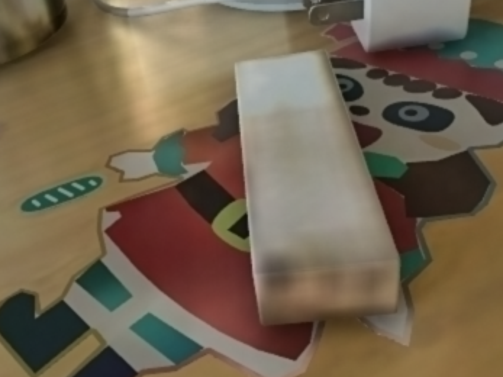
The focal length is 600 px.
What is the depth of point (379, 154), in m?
0.144
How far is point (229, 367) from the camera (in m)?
0.106
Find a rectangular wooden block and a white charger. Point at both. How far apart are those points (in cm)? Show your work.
Rectangular wooden block: pixel (316, 224), depth ≈ 10.9 cm
White charger: pixel (421, 10), depth ≈ 17.0 cm
Gap across the image ≈ 7.0 cm
Depth gap = 17.0 - 10.9 = 6.1 cm
Straight-line distance = sqrt(gap across the image^2 + depth gap^2) = sqrt(7.0^2 + 6.1^2) = 9.3 cm
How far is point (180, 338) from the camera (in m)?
0.113
